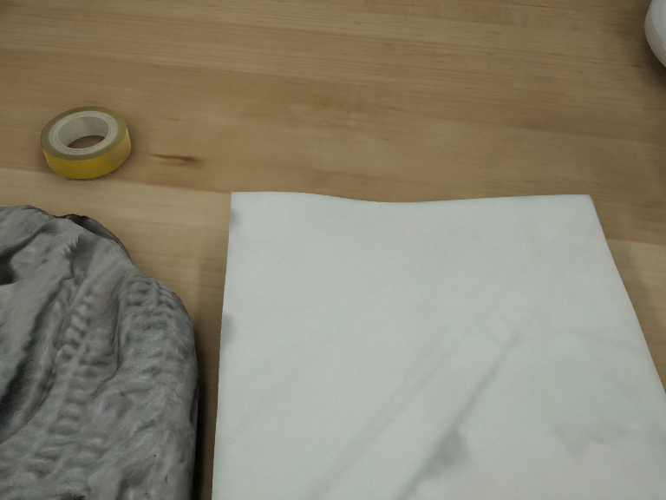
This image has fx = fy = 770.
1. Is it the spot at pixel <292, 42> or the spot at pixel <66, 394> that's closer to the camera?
The spot at pixel <66, 394>
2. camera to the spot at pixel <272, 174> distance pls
0.412 m
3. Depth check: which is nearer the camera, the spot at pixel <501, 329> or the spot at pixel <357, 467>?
The spot at pixel <357, 467>
